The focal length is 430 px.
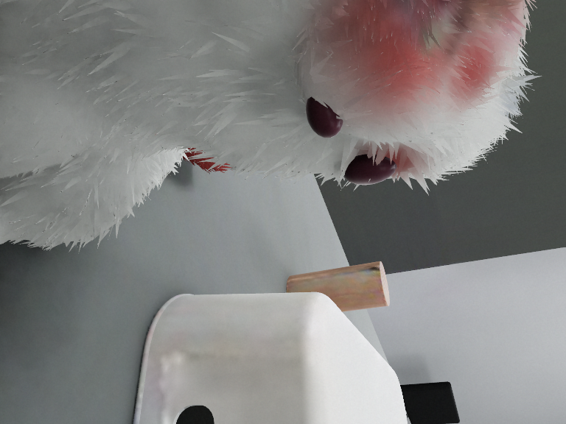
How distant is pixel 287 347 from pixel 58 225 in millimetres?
112

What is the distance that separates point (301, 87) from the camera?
8.1cm

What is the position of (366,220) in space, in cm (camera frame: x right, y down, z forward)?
(30.7, 3.1, 159.5)

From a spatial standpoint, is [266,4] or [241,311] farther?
[241,311]

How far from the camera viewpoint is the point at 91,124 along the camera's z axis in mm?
111

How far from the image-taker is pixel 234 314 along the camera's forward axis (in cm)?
22.1

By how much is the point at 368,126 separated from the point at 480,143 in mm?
31

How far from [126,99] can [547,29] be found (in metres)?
1.290

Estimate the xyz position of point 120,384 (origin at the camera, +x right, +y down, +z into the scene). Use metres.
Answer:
(-0.075, 0.080, 0.202)

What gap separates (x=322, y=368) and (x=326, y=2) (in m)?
0.162

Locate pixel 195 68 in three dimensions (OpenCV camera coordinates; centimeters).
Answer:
(-2.0, -3.3, 10.1)

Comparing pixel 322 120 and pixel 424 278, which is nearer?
pixel 322 120

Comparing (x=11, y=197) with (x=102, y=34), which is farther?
(x=11, y=197)

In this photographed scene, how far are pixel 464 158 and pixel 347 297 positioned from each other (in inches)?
12.86

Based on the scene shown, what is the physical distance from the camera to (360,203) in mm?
1544

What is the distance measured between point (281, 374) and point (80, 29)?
0.159 m

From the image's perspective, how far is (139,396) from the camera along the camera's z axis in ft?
0.683

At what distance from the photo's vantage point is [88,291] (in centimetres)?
19.5

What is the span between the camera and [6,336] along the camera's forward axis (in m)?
0.155

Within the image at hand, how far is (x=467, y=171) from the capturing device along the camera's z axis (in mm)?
1408

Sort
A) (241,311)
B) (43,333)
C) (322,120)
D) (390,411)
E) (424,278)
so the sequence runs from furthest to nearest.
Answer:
(424,278) → (390,411) → (241,311) → (43,333) → (322,120)

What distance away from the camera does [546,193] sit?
1432 millimetres

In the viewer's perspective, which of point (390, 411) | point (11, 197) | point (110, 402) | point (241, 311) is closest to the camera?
point (11, 197)
